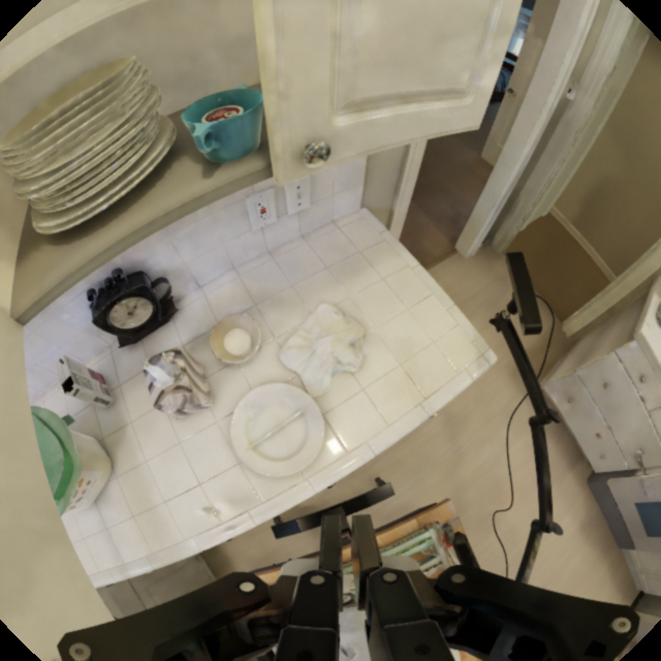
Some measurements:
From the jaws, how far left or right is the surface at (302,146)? left by 35 mm
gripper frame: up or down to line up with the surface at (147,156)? up
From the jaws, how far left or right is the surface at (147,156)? left by 235 mm
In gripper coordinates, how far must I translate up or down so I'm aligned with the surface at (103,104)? up by 311 mm
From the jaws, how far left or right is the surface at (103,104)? left by 229 mm
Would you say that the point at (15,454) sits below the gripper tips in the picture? no
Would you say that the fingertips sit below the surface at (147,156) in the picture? yes
